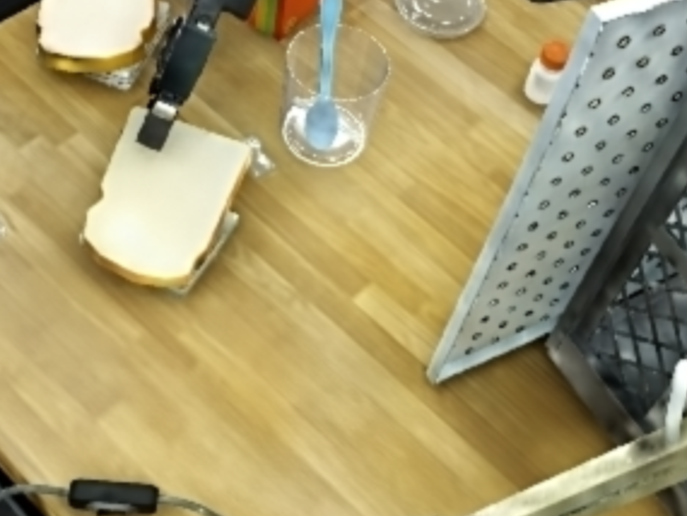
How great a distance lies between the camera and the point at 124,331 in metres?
0.92

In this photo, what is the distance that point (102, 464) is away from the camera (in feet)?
2.81

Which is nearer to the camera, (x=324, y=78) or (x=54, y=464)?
(x=54, y=464)

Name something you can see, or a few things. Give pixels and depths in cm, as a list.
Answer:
- black inline switch (116, 497): 82.2 cm

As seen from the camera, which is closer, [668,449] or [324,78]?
[668,449]

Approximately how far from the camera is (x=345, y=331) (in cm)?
94.9

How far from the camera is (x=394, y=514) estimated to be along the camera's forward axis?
86.6 centimetres

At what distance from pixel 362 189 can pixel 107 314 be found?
25.5cm

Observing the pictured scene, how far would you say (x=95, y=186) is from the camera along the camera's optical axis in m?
0.99

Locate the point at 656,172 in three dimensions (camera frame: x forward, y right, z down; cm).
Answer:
(75.4, 20.2, -5.5)

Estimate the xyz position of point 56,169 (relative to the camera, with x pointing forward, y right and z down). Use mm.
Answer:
(998, -247, -76)

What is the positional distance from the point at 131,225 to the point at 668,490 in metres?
0.46

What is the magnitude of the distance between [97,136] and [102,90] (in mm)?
54

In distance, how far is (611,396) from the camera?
900 mm

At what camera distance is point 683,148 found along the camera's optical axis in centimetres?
73.3

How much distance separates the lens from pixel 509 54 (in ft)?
3.79

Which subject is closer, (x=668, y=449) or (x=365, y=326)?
(x=668, y=449)

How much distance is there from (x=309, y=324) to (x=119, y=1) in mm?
361
